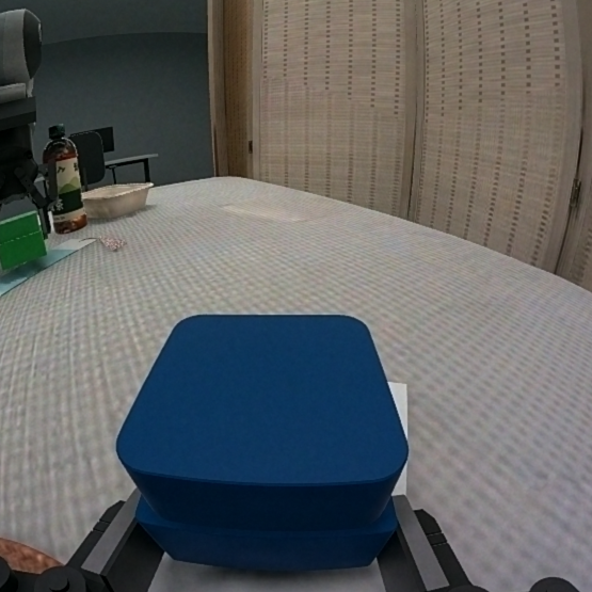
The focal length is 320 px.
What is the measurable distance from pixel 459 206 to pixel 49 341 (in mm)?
781

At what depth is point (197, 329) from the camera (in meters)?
0.095

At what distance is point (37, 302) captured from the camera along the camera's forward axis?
0.808 ft

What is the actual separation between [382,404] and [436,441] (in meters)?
0.091

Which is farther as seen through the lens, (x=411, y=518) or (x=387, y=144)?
(x=387, y=144)

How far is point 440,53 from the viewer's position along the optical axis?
1.932 feet

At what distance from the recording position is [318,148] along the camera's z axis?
2.982ft

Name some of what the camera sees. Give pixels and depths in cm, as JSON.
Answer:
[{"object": "green block", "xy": [16, 241], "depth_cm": 27.8}, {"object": "beige rectangular tray", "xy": [129, 195], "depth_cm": 52.8}, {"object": "blue block", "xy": [281, 450], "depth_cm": 5.7}]

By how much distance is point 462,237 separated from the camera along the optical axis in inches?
26.74

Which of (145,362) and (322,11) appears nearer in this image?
(145,362)

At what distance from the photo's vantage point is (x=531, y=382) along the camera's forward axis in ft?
0.525

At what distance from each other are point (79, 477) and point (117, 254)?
0.305 metres

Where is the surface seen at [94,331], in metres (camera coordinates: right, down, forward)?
(-0.150, 0.026, 0.209)

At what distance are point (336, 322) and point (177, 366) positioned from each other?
1.91 inches

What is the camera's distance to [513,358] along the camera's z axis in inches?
7.14

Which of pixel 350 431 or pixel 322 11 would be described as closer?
pixel 350 431

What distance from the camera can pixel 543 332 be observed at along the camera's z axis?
0.678 feet

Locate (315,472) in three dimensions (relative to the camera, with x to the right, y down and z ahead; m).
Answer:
(0.004, 0.032, 0.052)
